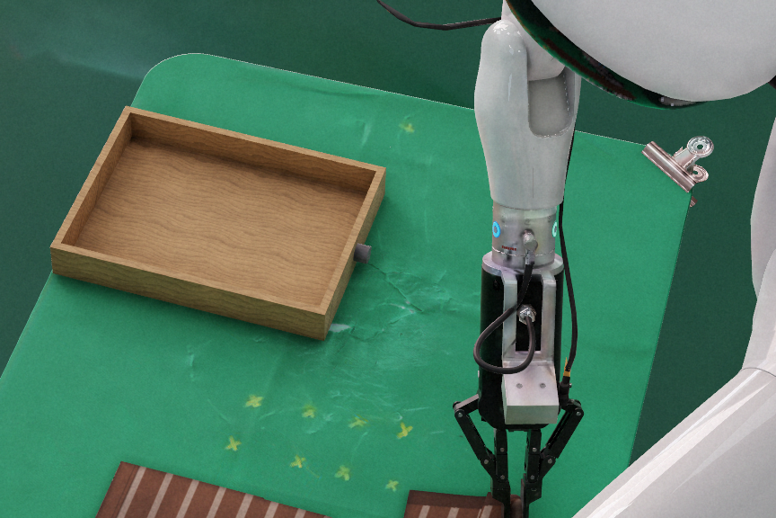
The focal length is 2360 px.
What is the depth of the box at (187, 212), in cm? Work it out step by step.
True size ≈ 29.9 cm
Opposite edges: (82, 186), (370, 258)
Size in the image = √((370 − 82)² + (258 − 186)²) = 297 px
Distance = focal length × true size ÷ size in the image = 2360 × 29.9 ÷ 297 = 237.6 cm
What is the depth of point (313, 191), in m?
2.423
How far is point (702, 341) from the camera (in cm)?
320.7
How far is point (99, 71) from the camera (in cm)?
348.9
